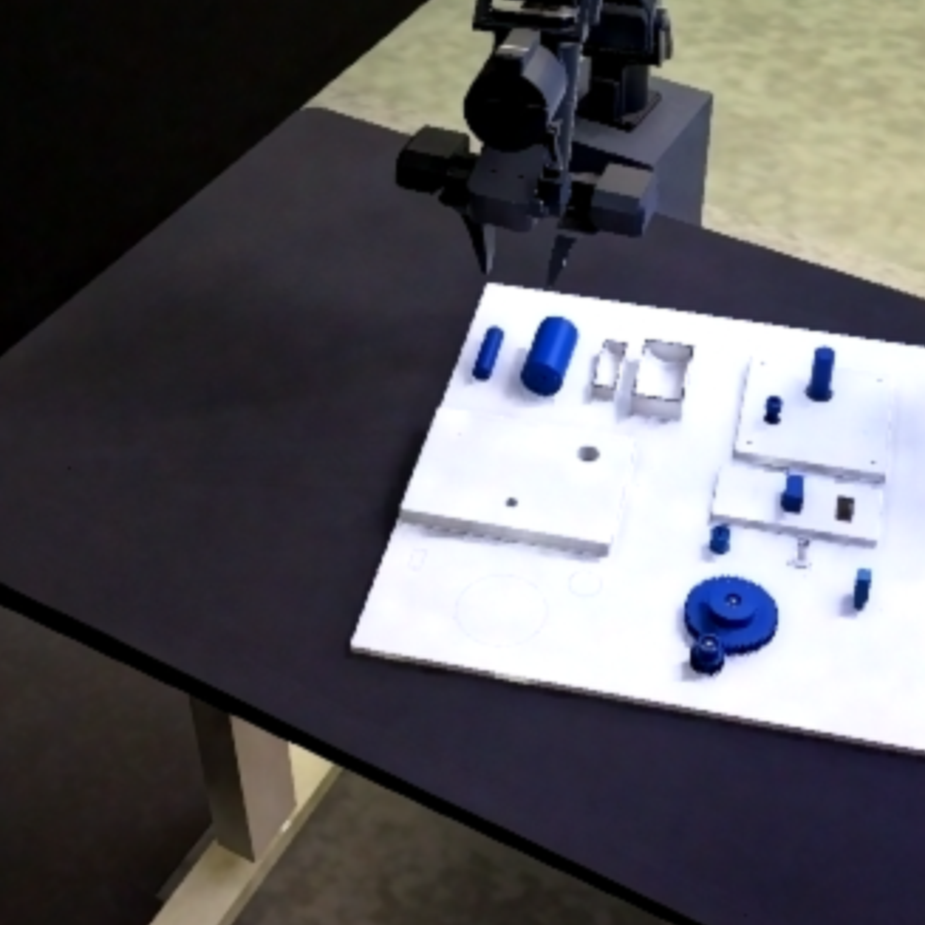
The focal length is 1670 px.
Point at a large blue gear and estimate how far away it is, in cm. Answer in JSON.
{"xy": [739, 629], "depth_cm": 109.7}
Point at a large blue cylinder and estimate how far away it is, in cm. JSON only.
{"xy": [541, 355], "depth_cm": 126.7}
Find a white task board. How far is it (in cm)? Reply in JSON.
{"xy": [598, 499], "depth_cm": 117.9}
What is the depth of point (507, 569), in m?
1.145
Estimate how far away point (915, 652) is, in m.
1.098
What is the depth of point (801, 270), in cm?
141.7
